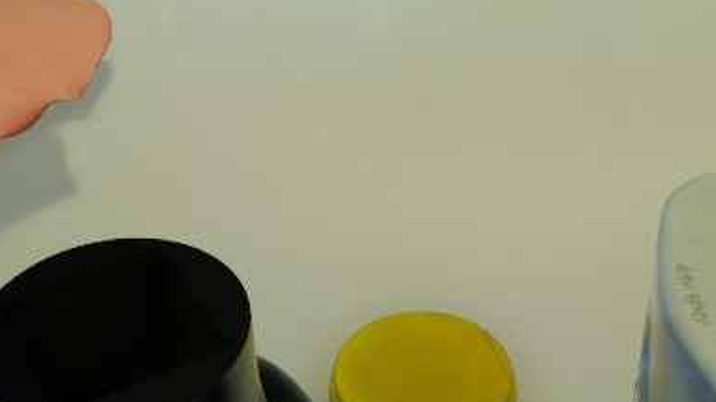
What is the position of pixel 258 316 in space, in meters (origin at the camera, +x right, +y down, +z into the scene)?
(-0.025, 0.029, 0.288)

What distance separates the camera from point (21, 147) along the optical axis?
1.164 feet

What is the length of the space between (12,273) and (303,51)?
138mm

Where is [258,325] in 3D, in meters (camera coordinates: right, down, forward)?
(-0.025, 0.031, 0.285)

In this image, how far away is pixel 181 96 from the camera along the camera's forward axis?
37.6cm

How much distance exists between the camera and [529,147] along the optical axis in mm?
344

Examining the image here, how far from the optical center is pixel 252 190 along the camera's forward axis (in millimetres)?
332

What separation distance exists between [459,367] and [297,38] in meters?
0.187

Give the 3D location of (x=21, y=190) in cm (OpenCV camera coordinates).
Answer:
(-10.1, -0.3, 33.6)

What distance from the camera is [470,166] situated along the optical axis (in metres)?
0.338

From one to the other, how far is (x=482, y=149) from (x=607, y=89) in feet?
0.172

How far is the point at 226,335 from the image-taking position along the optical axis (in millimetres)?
129

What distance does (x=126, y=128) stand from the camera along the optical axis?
36.1 centimetres

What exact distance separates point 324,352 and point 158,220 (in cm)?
7.3

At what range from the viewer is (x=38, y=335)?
0.140m

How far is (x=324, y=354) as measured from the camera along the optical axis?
27.6cm
